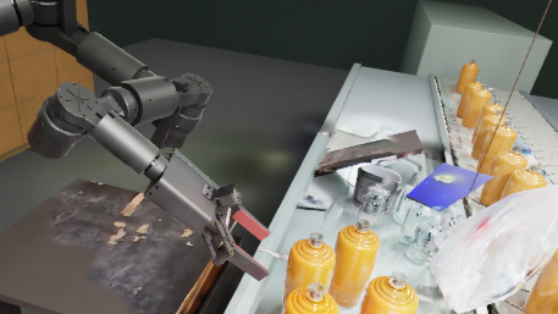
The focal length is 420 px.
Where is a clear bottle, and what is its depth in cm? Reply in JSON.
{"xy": [423, 243], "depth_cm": 101.1}
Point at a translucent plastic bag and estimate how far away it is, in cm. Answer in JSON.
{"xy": [513, 258], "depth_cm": 74.1}
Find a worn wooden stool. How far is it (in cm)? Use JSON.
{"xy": [126, 270], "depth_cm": 116.9}
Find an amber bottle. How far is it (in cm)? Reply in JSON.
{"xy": [303, 308], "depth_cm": 63.2}
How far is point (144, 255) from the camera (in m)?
1.231
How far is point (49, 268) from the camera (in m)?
1.148
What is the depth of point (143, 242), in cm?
128.5
